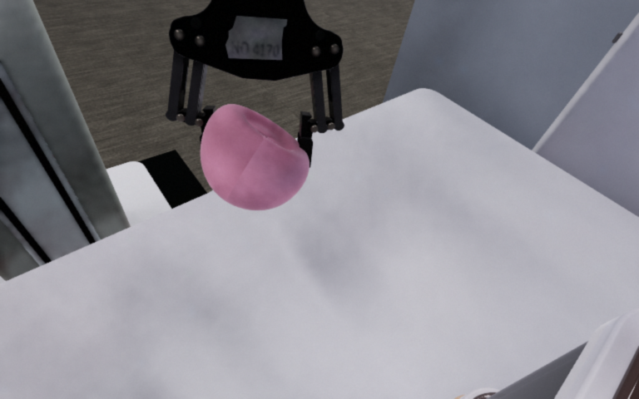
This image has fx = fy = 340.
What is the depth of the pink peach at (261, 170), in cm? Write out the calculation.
Physical size ~ 6.0 cm
Opposite edges: (203, 131), (296, 193)
Size in the image = sqrt((296 - 203)**2 + (193 - 131)**2) = 112 px
Distance from the camera = focal length * physical size / size in the image = 340 * 6.0 / 112 = 18.2 cm
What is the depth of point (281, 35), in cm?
18.2
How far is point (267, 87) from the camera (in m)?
1.872
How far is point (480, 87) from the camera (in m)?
0.586
